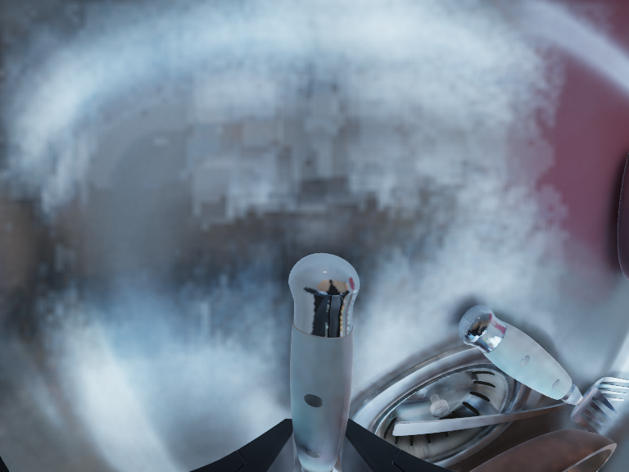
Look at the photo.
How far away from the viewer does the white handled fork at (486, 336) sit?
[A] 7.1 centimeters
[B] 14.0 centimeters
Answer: A
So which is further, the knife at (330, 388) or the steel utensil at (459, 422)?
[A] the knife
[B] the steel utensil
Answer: B
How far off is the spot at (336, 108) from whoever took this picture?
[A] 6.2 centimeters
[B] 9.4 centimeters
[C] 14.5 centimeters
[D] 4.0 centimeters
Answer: A
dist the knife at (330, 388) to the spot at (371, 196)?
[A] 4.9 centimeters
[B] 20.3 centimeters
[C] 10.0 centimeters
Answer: A
